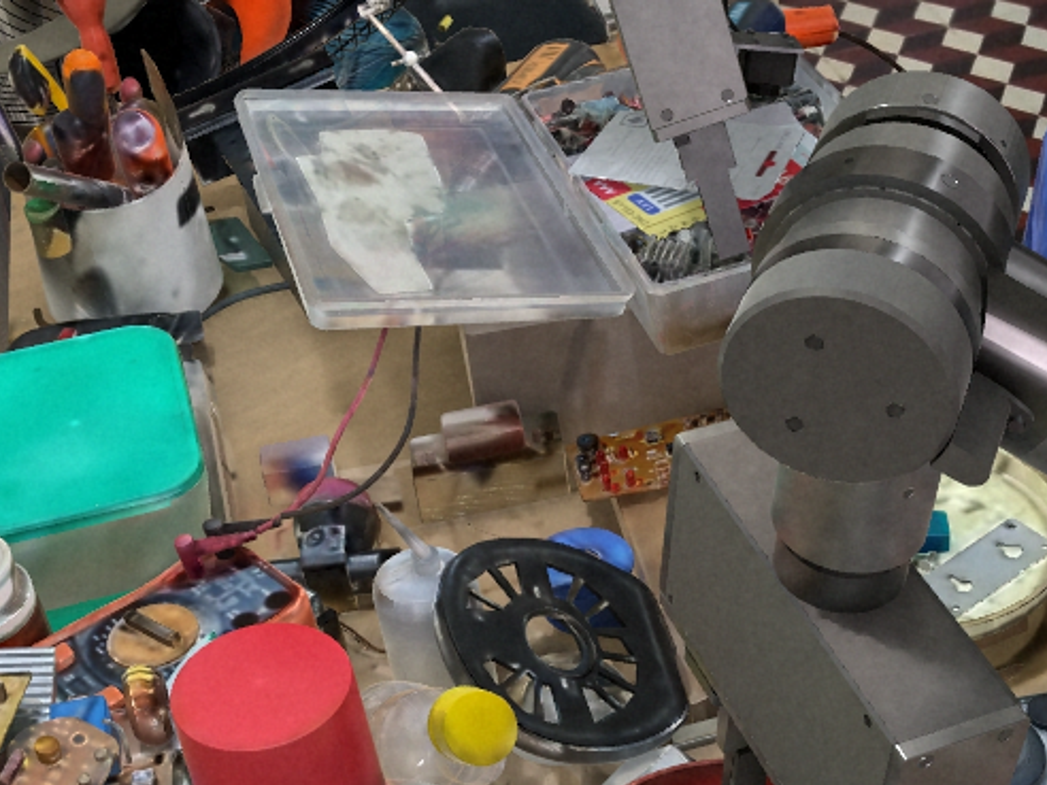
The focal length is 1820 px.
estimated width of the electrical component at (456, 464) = 58 mm
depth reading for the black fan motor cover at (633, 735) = 831 mm
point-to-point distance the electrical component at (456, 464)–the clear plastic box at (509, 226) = 133 mm
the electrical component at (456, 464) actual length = 83 mm
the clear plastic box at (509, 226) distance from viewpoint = 988 mm
